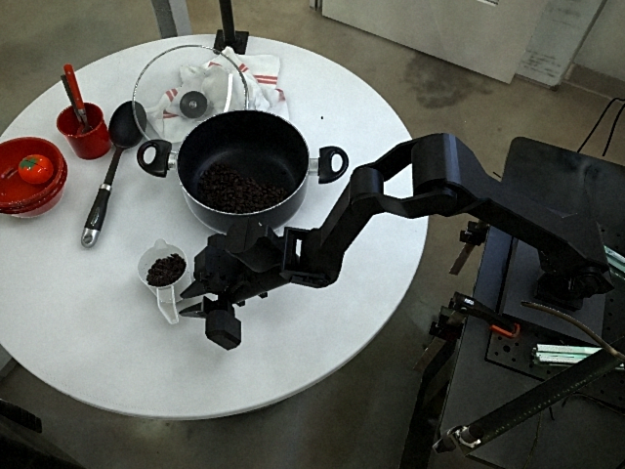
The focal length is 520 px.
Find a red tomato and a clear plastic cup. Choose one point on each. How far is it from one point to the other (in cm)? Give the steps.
Red tomato: pixel (35, 165), depth ≈ 98.2 cm
Clear plastic cup: pixel (169, 295), depth ≈ 85.2 cm
Offset in the image plane ≈ 36.6 cm
Depth offset = 98.2 − 85.2 = 13.0 cm
Distance = √(offset in the image plane² + depth offset²) = √(36.6² + 13.0²) = 38.8 cm
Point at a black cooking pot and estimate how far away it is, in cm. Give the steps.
Pixel: (224, 138)
Edge pixels: (194, 213), (280, 117)
Size in pixels = √((280 − 194)² + (213 − 117)²) = 129 px
Real size ≈ 25.5 cm
Distance = focal length × real size ÷ size in pixels = 520 × 25.5 ÷ 129 = 102.8 cm
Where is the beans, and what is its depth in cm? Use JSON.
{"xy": [227, 189], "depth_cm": 103.8}
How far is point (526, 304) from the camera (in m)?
0.403
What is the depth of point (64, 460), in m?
1.226
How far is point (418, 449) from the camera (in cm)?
143.6
